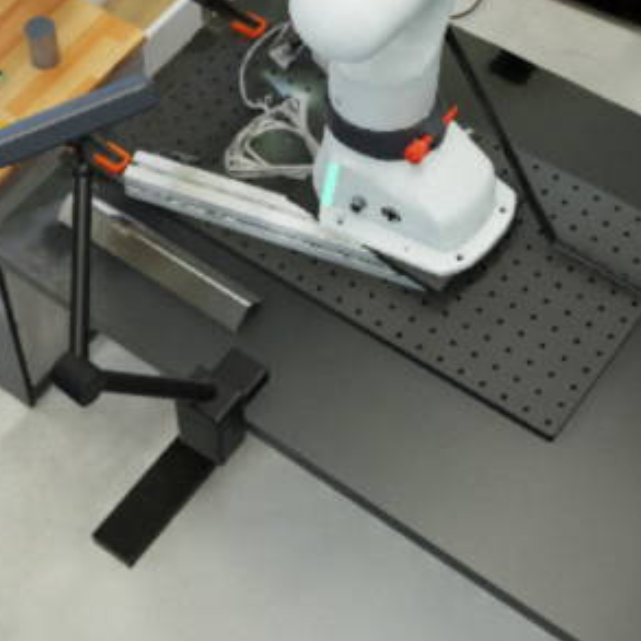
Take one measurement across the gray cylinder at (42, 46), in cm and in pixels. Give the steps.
Actual size ≈ 7.2 cm
Edge pixels: (38, 17), (46, 69)
Size in pixels = sqrt((46 - 38)^2 + (69 - 17)^2) = 53 px
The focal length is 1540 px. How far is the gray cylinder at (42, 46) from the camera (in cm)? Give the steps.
Distance from the camera = focal length * actual size / size in pixels = 1540 * 7.2 / 53 = 209.2 cm
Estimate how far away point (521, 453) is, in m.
1.55
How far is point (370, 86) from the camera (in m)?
1.52
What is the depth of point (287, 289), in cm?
169.7
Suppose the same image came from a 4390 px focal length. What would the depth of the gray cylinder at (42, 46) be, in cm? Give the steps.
Distance from the camera = focal length * actual size / size in pixels = 4390 * 7.2 / 53 = 596.4 cm
